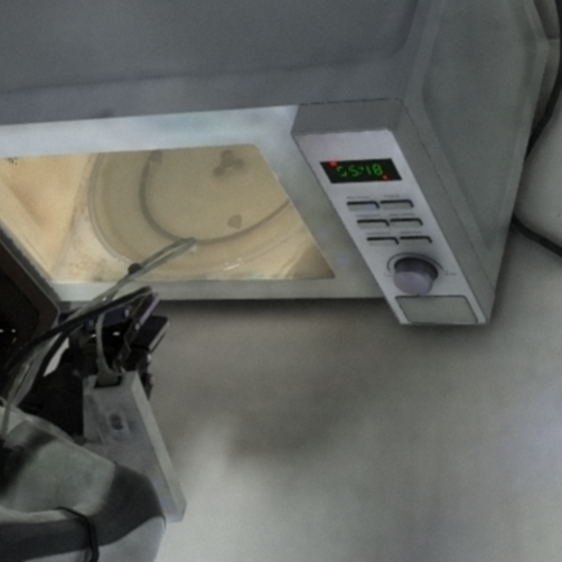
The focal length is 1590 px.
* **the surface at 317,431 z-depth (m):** 1.28
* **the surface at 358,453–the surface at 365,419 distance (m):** 0.03
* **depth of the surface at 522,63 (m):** 1.33
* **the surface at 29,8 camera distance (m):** 1.33
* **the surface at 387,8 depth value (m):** 1.16
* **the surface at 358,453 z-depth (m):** 1.25
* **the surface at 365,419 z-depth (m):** 1.27
